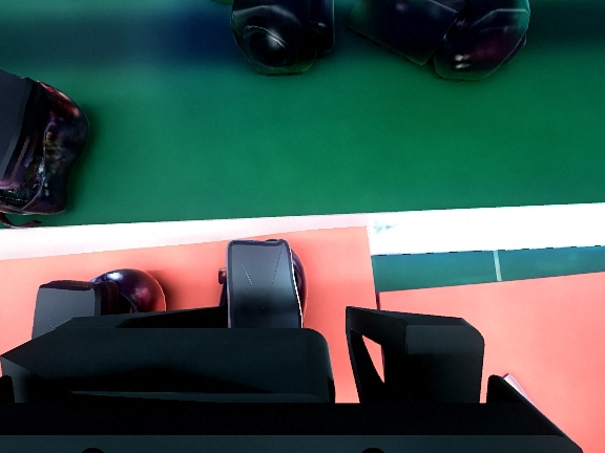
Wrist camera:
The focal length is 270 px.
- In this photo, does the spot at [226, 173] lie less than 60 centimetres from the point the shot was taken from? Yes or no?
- yes
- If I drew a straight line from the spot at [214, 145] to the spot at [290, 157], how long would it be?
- 7.3 centimetres
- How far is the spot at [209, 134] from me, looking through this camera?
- 25.3 centimetres
